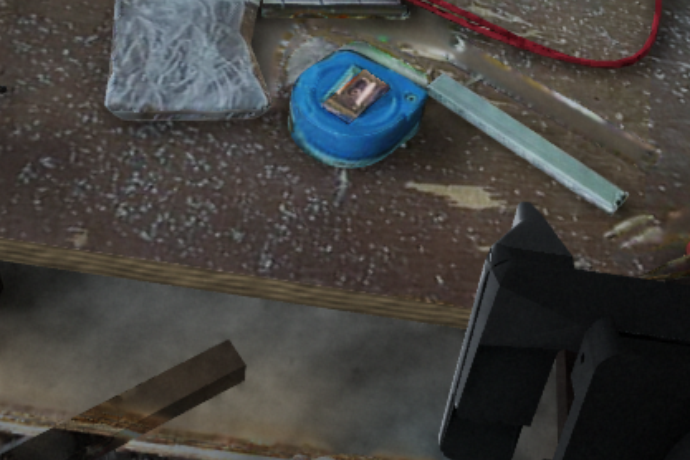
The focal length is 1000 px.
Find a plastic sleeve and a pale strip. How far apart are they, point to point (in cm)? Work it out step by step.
Plastic sleeve: at (172, 58), depth ≈ 46.3 cm
Pale strip: at (568, 171), depth ≈ 48.2 cm
Gap across the image ≈ 19.2 cm
Depth gap = 48.2 - 46.3 = 1.9 cm
Straight-line distance = sqrt(gap across the image^2 + depth gap^2) = sqrt(19.2^2 + 1.9^2) = 19.3 cm
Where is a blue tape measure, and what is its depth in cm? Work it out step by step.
Pixel: (368, 110)
Edges: (294, 83), (404, 142)
Span in pixels = sqrt((404 - 294)^2 + (142 - 83)^2) = 125 px
Real span ≈ 5.8 cm
Distance = focal length * real span / span in pixels = 1000 * 5.8 / 125 = 46.4 cm
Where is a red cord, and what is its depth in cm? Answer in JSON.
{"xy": [619, 63], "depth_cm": 53.5}
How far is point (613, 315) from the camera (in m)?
0.23
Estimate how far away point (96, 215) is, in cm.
42.7
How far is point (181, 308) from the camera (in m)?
1.34
